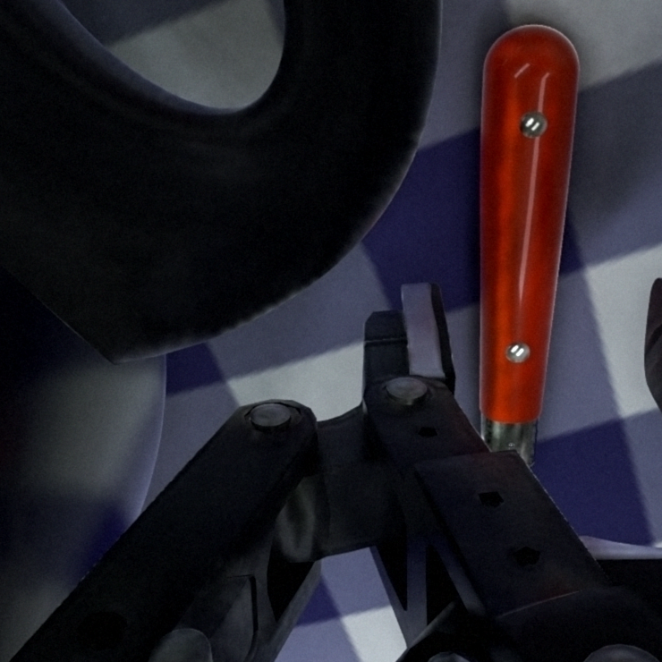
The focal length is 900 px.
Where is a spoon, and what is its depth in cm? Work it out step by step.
Position in the image: (540, 142)
Edge pixels: (480, 241), (560, 248)
Size in the image = sqrt((560 - 480)^2 + (248 - 241)^2) = 80 px
Physical size: about 1.6 cm
Distance from the camera = focal length * physical size / size in the image = 900 * 1.6 / 80 = 18.0 cm
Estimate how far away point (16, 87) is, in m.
0.072
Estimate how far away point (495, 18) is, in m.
0.174
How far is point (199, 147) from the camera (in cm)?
7.4
